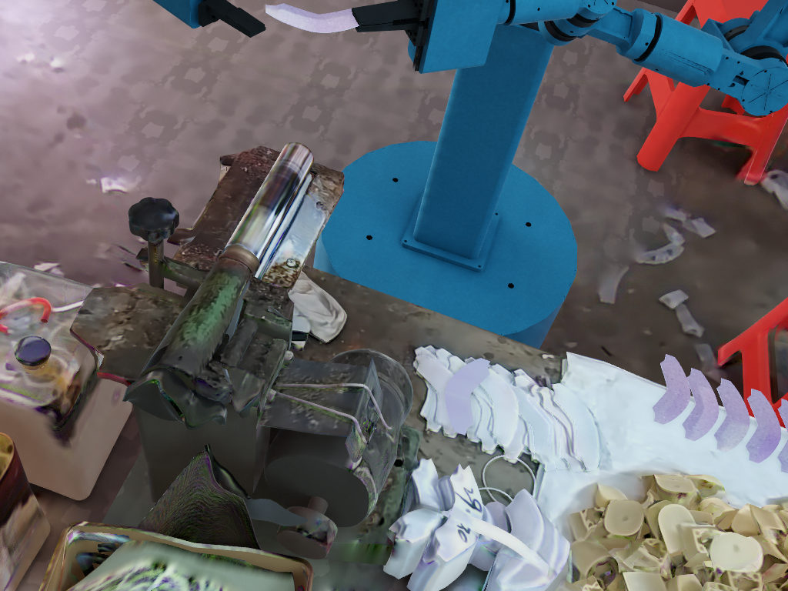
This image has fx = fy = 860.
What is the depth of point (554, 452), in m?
1.049
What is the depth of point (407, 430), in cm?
96.1
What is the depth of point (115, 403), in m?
1.634
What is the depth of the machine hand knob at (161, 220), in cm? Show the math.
Real size ≈ 4.3 cm
Edges: (129, 220), (179, 220)
Size in the image = 179 - 129 = 50 px
Distance = focal length * real size / size in the image = 860 * 4.3 / 50 = 74.0 cm
